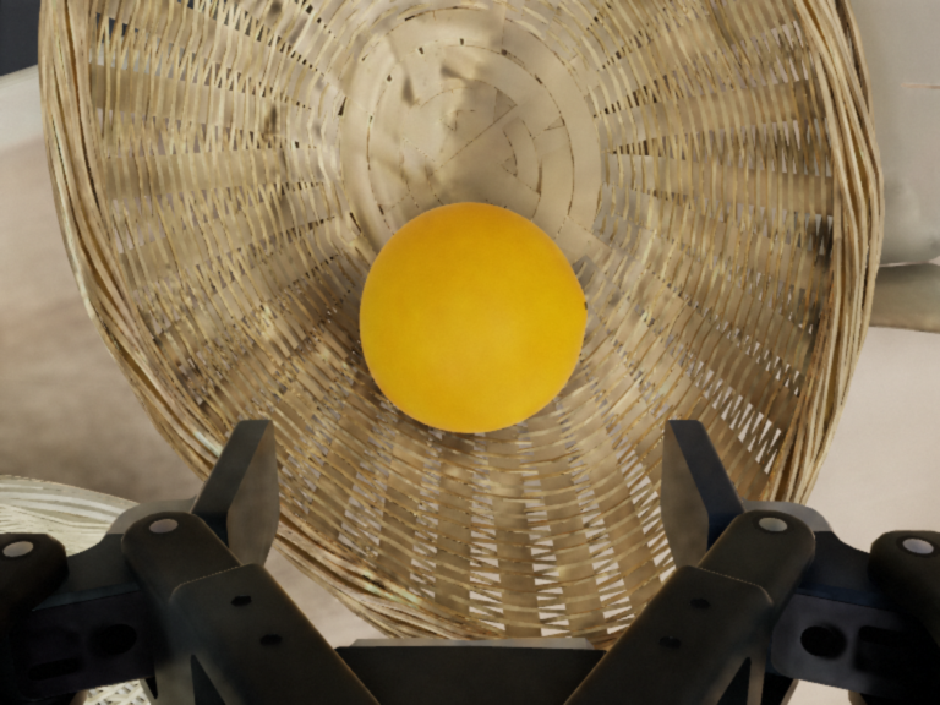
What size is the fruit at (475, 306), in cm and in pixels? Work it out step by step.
Actual span ~ 5.6 cm
Edge pixels: (435, 428), (508, 209)
Apparent span = sqrt((508 - 435)**2 + (428 - 209)**2) = 231 px
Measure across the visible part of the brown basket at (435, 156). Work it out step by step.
Actual span ~ 17.2 cm
Edge pixels: (94, 325), (868, 325)
Apparent span = 868 - 94 = 774 px
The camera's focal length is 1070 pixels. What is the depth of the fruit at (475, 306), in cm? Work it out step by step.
Depth = focal length * actual span / apparent span = 1070 * 5.6 / 231 = 25.9 cm
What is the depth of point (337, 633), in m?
0.330
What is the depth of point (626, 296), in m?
0.291
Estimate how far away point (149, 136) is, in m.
0.246
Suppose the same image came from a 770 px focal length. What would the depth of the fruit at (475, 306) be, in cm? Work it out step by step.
Depth = focal length * actual span / apparent span = 770 * 5.6 / 231 = 18.7 cm
